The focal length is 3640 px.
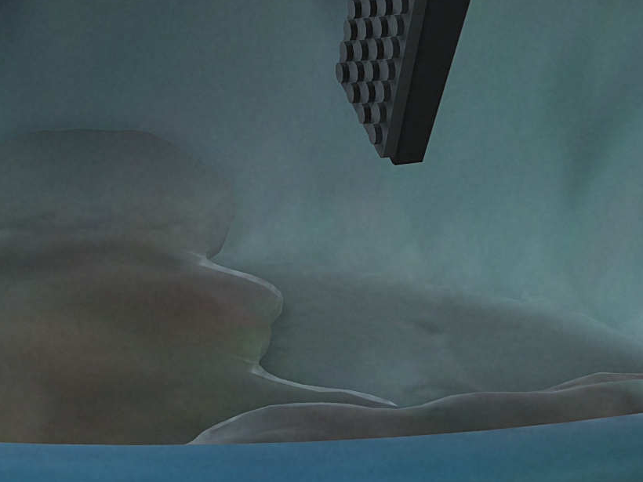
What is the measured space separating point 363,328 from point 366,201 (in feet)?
0.101

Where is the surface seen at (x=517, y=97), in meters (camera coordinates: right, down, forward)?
(0.031, -0.023, 0.581)

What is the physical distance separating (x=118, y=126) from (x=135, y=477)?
0.930ft

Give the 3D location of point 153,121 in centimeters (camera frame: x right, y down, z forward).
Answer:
(-2.8, -2.0, 59.5)

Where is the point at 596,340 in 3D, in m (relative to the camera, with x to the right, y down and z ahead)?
(0.043, 0.016, 0.567)

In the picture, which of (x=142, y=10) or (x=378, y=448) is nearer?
(x=378, y=448)

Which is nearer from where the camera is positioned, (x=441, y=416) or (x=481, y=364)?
(x=441, y=416)

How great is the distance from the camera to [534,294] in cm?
57.9

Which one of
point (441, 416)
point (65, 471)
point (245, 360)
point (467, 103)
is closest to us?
point (65, 471)

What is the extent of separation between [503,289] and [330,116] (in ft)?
0.132

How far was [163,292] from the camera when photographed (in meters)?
0.567

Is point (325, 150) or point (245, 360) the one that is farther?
point (325, 150)

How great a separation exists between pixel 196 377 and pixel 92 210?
0.204 ft

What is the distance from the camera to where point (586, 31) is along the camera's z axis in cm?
57.4

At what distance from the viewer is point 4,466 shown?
31.6cm

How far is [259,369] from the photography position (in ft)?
1.792

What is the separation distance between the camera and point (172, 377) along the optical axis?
536 mm

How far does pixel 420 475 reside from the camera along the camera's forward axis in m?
0.317

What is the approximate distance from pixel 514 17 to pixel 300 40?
3.6 cm

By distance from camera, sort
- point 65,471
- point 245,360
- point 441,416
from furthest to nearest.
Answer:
point 245,360
point 441,416
point 65,471

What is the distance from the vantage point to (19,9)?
23.25 inches

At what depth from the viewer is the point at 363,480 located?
1.036 feet

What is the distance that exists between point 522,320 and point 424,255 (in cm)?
2.4
